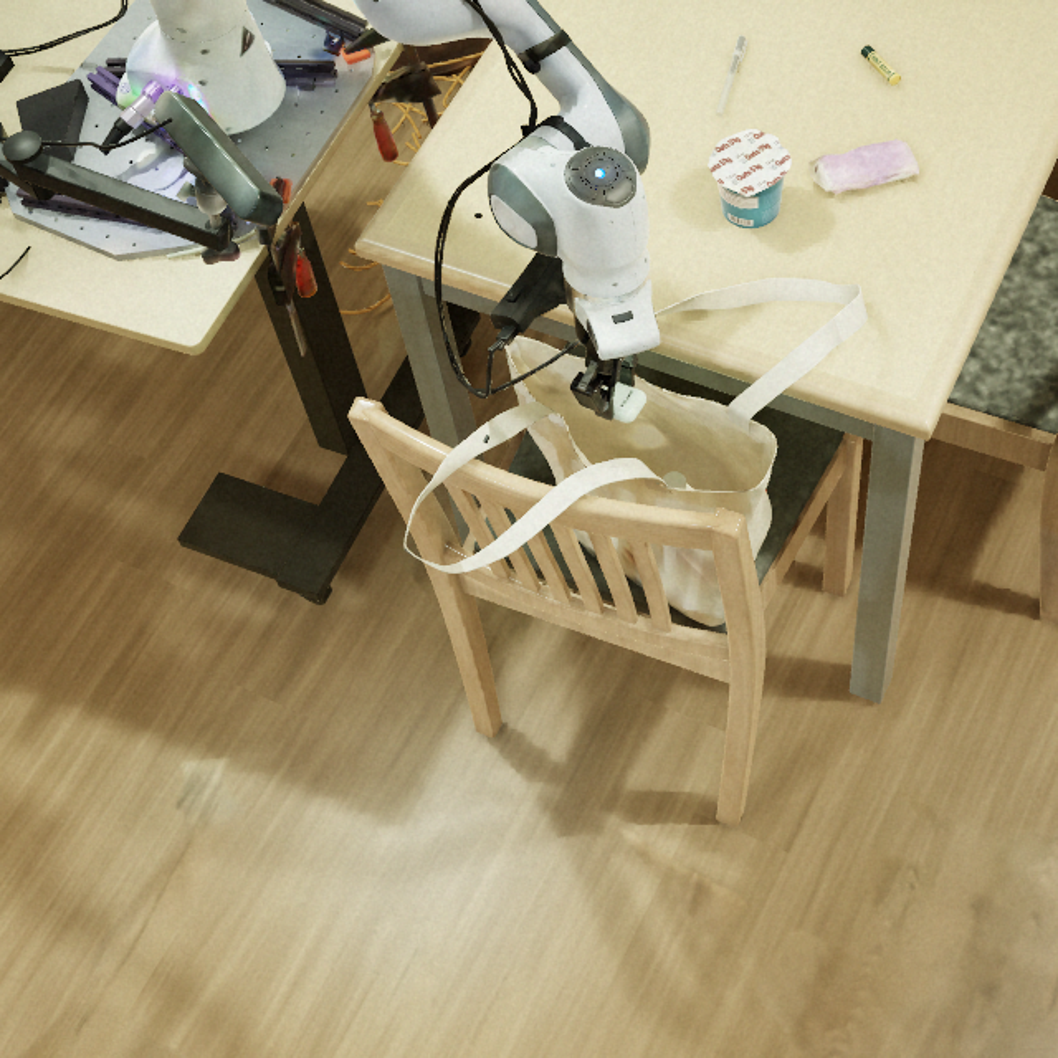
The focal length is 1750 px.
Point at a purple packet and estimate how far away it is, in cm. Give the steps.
Position in the image: (895, 154)
Endpoints: (813, 179), (913, 155)
Size in pixels = √((913 − 813)² + (179 − 155)²) = 103 px
Real size ≈ 12.5 cm
Depth = focal length × real size ÷ size in pixels = 1750 × 12.5 ÷ 103 = 212.4 cm
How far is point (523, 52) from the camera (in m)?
1.754
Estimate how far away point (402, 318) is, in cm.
235.2
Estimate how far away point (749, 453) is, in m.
2.089
